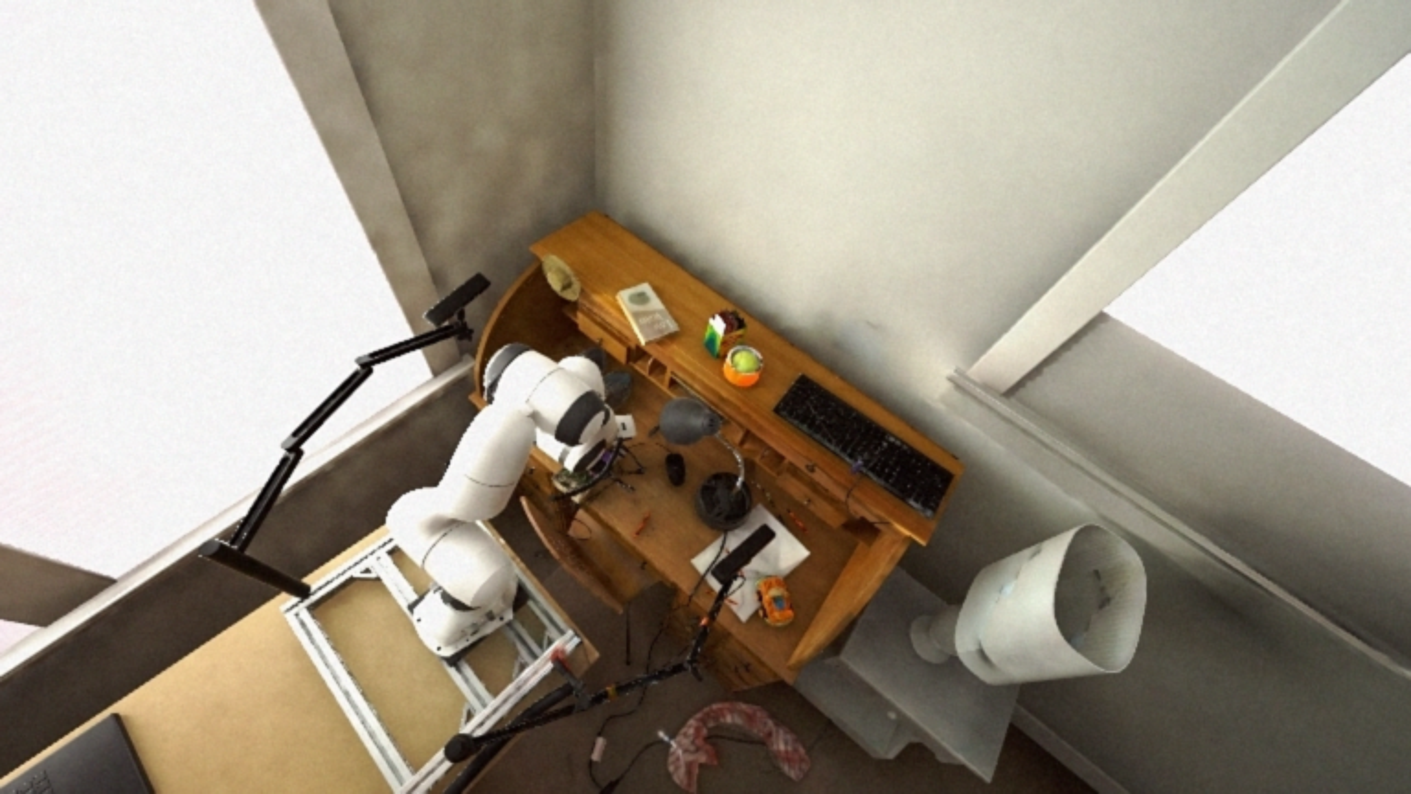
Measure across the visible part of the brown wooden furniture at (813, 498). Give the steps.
Real size ≈ 20.1 cm
Edge pixels: (781, 474), (843, 521)
Size in pixels = sqrt((843 - 781)^2 + (521 - 474)^2) = 78 px
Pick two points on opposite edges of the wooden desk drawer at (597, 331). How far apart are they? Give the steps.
Real size ≈ 21.4 cm
Edge pixels: (576, 315), (629, 356)
Size in pixels = sqrt((629 - 576)^2 + (356 - 315)^2) = 67 px
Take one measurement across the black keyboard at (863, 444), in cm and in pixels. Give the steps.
Real size ≈ 42.2 cm
Edge pixels: (786, 393), (942, 497)
Size in pixels = sqrt((942 - 786)^2 + (497 - 393)^2) = 187 px
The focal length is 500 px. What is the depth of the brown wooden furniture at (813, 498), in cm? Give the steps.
Distance from the camera = focal length * real size / size in pixels = 500 * 20.1 / 78 = 128.8 cm
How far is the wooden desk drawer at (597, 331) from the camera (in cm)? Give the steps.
Distance from the camera = focal length * real size / size in pixels = 500 * 21.4 / 67 = 159.7 cm
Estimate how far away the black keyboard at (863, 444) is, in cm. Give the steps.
Distance from the camera = focal length * real size / size in pixels = 500 * 42.2 / 187 = 112.8 cm
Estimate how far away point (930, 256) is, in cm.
105.8
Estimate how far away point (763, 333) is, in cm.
133.9
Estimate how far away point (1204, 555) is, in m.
1.082
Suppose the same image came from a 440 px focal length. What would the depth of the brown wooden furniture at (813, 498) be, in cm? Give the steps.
Distance from the camera = focal length * real size / size in pixels = 440 * 20.1 / 78 = 113.4 cm
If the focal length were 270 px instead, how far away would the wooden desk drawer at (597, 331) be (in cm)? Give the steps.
Distance from the camera = focal length * real size / size in pixels = 270 * 21.4 / 67 = 86.2 cm
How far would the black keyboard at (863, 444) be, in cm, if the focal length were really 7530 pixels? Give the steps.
Distance from the camera = focal length * real size / size in pixels = 7530 * 42.2 / 187 = 1699.3 cm
